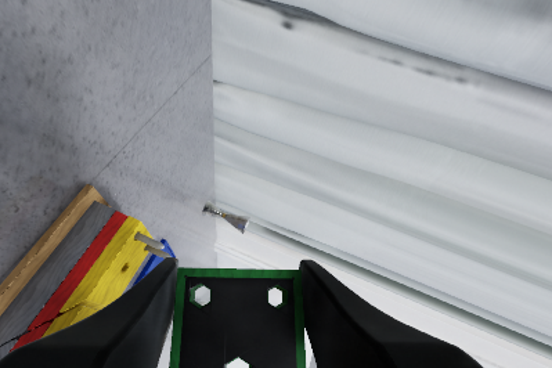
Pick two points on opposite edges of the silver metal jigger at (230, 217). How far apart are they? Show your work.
Real span: about 11.9 cm
Edges: (203, 206), (247, 225)
Apparent span = sqrt((247 - 203)^2 + (225 - 206)^2) = 48 px
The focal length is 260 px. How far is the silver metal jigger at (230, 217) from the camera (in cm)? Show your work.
Distance from the camera = focal length * real span / apparent span = 260 * 11.9 / 48 = 64.5 cm
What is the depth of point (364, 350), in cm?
6.5
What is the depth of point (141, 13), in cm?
23.1
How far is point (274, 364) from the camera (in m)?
0.11
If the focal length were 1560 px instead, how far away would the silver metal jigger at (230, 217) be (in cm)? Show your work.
Distance from the camera = focal length * real span / apparent span = 1560 * 11.9 / 48 = 386.8 cm
